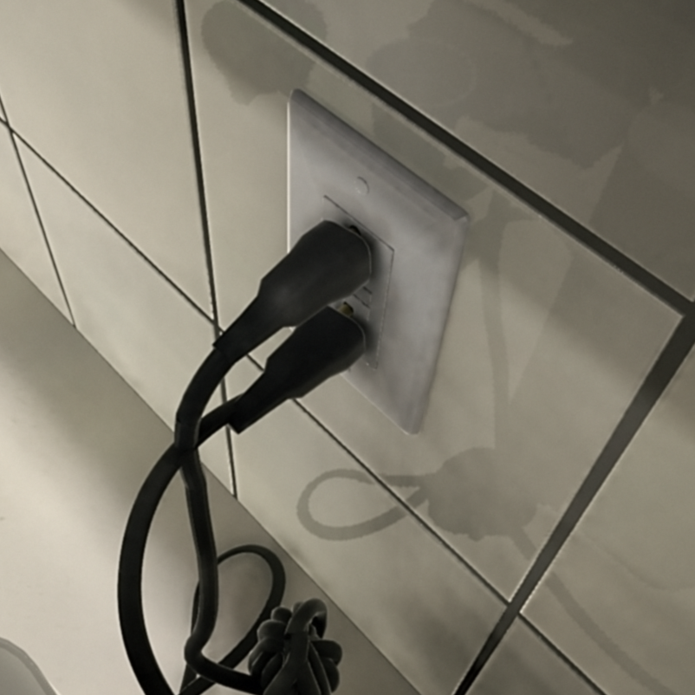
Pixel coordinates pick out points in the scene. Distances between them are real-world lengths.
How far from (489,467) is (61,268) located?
0.410 meters

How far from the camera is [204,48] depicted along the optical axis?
1.005 feet

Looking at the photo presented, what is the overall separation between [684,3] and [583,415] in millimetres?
125

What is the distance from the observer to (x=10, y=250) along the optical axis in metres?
0.708

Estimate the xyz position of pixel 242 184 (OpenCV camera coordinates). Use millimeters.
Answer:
(-41, -64, 341)

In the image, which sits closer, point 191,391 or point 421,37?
point 421,37

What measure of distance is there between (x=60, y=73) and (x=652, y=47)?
0.321 m

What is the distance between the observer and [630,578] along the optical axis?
0.288 m

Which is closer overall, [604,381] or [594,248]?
[594,248]

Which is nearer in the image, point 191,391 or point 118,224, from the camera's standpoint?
point 191,391

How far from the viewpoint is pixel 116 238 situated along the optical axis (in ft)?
1.614

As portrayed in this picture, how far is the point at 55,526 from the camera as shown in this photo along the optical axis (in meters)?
0.594

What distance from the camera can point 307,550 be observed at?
1.799 feet

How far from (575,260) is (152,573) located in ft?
1.432

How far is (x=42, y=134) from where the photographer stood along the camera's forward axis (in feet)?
1.607

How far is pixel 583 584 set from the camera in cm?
31.3

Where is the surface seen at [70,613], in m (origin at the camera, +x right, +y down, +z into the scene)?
(-0.181, 0.174, 0.559)

